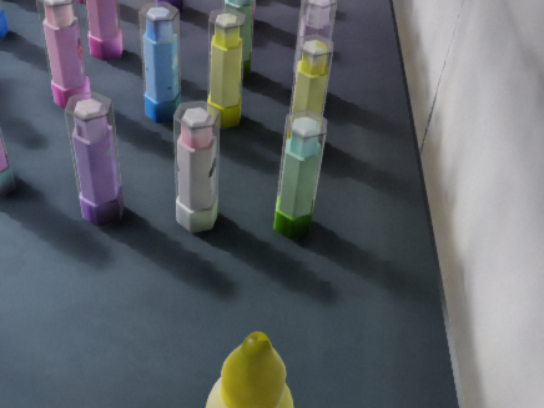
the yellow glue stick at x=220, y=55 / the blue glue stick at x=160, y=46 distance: 0.04 metres
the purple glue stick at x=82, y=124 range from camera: 0.34 metres
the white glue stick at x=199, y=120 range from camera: 0.34 metres
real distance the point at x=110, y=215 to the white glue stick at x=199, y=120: 0.08 metres
